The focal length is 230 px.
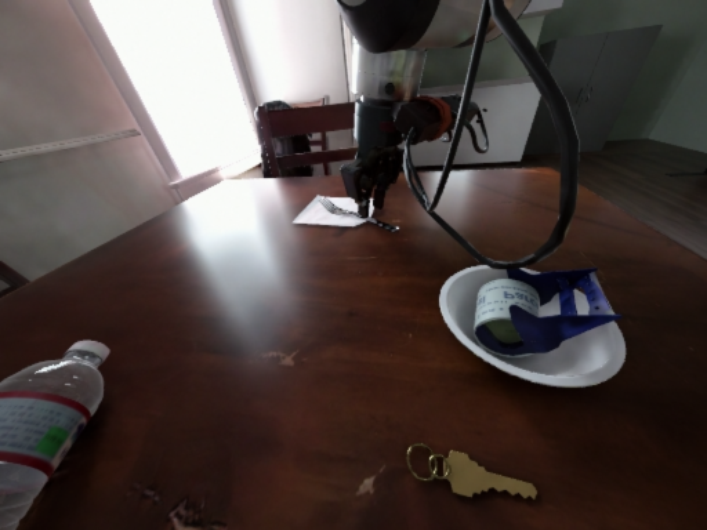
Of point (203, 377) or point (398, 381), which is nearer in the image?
point (398, 381)

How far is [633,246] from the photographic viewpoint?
0.321 meters

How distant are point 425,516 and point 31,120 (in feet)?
4.585

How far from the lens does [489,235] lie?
0.378 meters

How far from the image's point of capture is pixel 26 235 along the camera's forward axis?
757 millimetres

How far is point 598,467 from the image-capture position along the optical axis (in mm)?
150

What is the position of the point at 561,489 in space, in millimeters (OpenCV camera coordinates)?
(128, 139, 144)

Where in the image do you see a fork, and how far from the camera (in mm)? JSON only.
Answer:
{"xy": [391, 228], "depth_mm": 419}

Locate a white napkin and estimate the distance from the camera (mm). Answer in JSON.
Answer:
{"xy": [318, 217], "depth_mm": 493}

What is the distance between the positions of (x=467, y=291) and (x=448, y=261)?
0.268 feet

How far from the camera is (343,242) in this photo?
406 mm

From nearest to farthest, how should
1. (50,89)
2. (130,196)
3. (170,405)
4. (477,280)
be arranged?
(170,405), (477,280), (50,89), (130,196)

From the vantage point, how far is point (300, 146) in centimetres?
155.9

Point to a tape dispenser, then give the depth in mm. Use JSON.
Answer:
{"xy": [514, 309], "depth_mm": 179}

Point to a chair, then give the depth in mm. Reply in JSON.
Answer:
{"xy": [282, 122], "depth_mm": 757}

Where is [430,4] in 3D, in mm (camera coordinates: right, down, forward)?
(49, -165, 147)

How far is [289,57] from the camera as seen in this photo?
60.79 inches

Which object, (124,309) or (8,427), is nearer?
(8,427)

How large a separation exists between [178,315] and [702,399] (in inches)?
19.78

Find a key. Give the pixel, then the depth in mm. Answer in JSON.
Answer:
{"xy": [472, 475], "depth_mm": 151}

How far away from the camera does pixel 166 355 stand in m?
0.252

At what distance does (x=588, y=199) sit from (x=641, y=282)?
255mm
